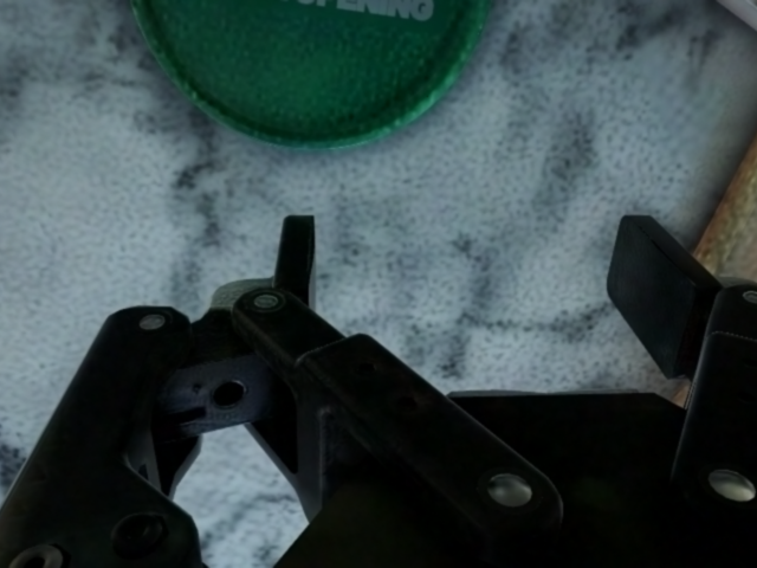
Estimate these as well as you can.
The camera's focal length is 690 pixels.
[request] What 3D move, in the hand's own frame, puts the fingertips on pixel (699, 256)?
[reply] To get to pixel (699, 256): 7.2 centimetres to the right, 1.5 centimetres down and 1.6 centimetres forward.
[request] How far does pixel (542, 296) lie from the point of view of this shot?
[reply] Estimated at 20.4 centimetres.
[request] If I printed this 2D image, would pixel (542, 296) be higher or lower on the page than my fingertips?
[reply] Pixel (542, 296) is lower in the 2D image.
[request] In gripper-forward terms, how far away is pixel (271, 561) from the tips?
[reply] Still 0.8 centimetres.
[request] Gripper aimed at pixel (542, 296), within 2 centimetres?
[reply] no
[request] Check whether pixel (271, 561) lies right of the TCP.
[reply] no
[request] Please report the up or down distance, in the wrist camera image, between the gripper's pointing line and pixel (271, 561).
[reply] 12.6 centimetres down in the wrist view.
